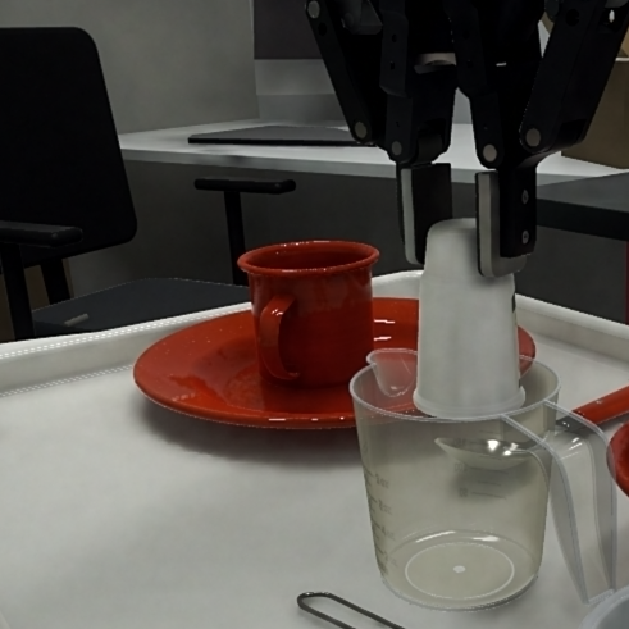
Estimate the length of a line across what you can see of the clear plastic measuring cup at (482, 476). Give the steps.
Real size: about 9.7 cm
Edges: (365, 483), (614, 470)
Size in the image = sqrt((614 - 365)^2 + (483 - 470)^2) = 249 px
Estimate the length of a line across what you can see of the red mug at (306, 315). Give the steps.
Real size: about 7.7 cm
Edges: (252, 315), (372, 315)
Size in the image = 372 - 252 = 120 px
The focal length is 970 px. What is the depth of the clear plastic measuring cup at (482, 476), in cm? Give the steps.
Depth = focal length * real size / size in the image = 970 * 9.7 / 249 = 37.8 cm
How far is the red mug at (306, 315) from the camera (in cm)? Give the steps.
Depth = focal length * real size / size in the image = 970 * 7.7 / 120 = 62.2 cm
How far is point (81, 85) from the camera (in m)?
1.959
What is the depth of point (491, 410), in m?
0.370
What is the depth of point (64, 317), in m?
1.792
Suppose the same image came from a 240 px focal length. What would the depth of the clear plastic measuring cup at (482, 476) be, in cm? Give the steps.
Depth = focal length * real size / size in the image = 240 * 9.7 / 249 = 9.3 cm
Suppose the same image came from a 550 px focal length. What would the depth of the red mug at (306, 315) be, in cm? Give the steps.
Depth = focal length * real size / size in the image = 550 * 7.7 / 120 = 35.3 cm
